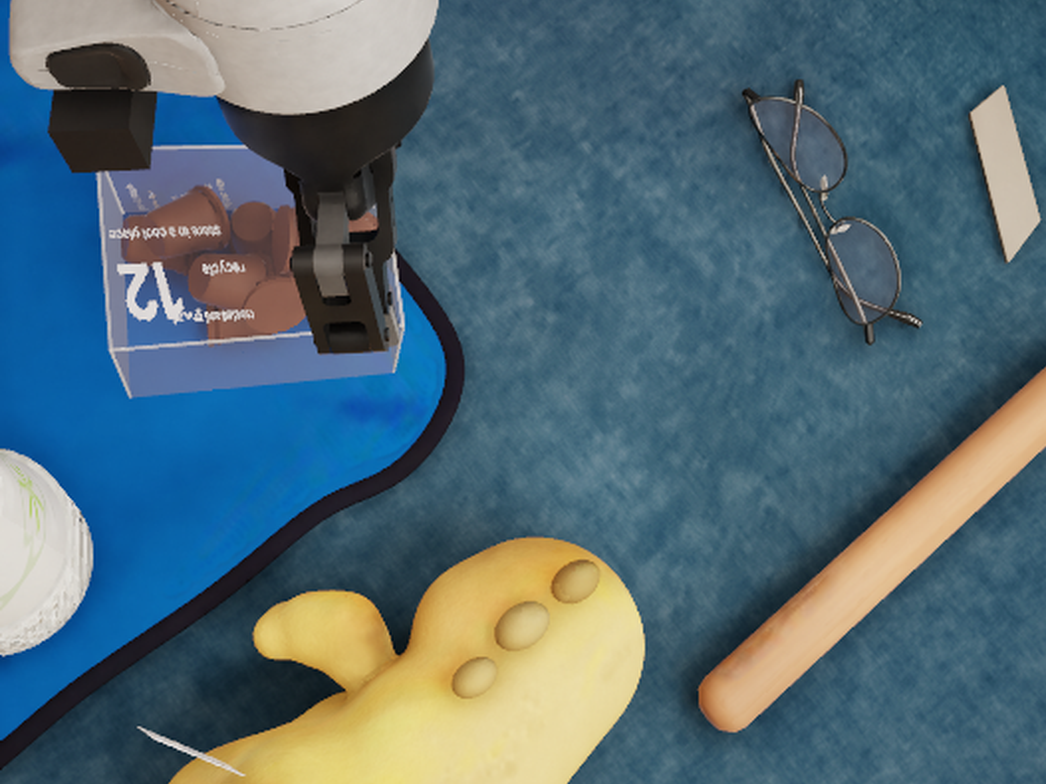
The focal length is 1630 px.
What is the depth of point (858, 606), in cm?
71.4
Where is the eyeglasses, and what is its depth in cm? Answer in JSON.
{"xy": [816, 169], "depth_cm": 78.5}
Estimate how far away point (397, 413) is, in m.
0.726
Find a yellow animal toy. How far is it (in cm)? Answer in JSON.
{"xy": [499, 642], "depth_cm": 61.1}
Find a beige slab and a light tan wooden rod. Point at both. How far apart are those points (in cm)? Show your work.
Beige slab: at (995, 167), depth ≈ 82.0 cm
Light tan wooden rod: at (739, 683), depth ≈ 69.0 cm
Difference across the image ≈ 26.4 cm
Depth difference = 82.0 - 69.0 = 13.0 cm
Distance = sqrt(difference across the image^2 + depth difference^2) = sqrt(26.4^2 + 13.0^2) = 29.4 cm
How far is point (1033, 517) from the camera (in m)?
0.769
